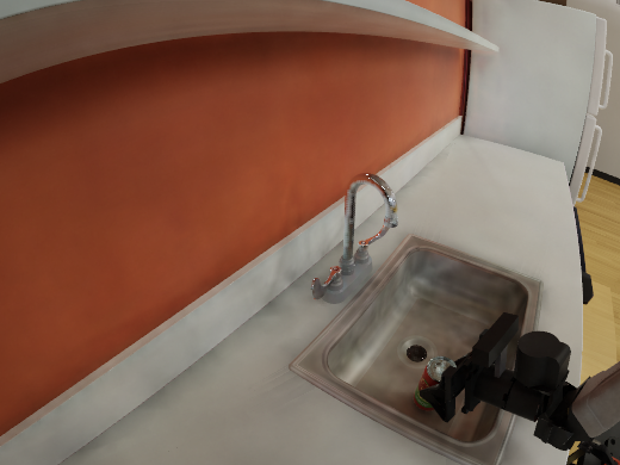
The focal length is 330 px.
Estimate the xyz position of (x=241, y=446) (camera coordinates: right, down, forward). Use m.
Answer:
(-0.089, 0.294, 0.374)

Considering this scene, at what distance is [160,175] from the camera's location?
371 millimetres

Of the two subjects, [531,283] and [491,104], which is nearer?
[531,283]

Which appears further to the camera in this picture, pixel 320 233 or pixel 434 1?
pixel 434 1

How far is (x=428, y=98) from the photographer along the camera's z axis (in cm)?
108.8

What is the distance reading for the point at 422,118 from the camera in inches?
42.72

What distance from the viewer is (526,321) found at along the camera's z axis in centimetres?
52.8

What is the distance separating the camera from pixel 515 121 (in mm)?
1416

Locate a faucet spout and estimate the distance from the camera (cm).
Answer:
(349,205), 56.8 cm

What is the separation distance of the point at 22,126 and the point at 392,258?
27.69 inches

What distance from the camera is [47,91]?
224 mm

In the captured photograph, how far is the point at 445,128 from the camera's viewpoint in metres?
1.33

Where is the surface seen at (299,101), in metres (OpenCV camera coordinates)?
(-0.016, -0.227, 0.539)

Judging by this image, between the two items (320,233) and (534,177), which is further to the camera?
(534,177)

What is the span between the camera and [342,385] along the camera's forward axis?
45.6 cm

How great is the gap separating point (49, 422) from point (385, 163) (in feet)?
3.16

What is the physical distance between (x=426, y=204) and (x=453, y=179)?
0.840ft

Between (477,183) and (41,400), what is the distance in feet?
4.28
